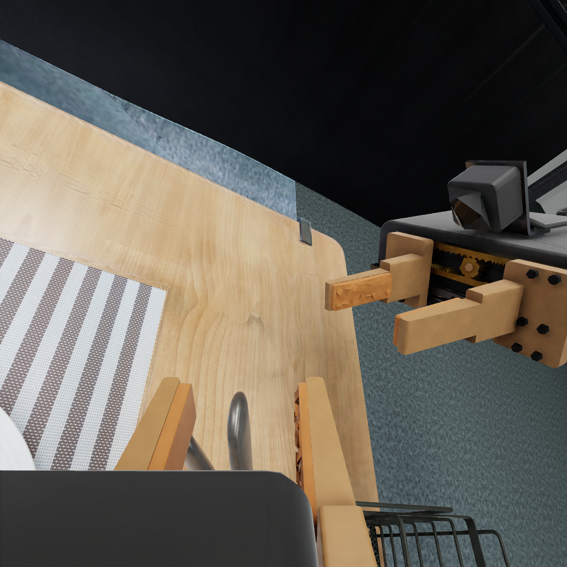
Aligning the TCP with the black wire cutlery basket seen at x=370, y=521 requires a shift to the right.
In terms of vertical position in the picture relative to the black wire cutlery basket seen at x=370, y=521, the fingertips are further up.
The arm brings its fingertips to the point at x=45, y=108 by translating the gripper 24.1 cm left, 5.7 cm up and 36.3 cm forward.
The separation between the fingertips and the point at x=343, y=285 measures 8.6 cm.
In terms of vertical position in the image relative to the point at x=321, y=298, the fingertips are further down.
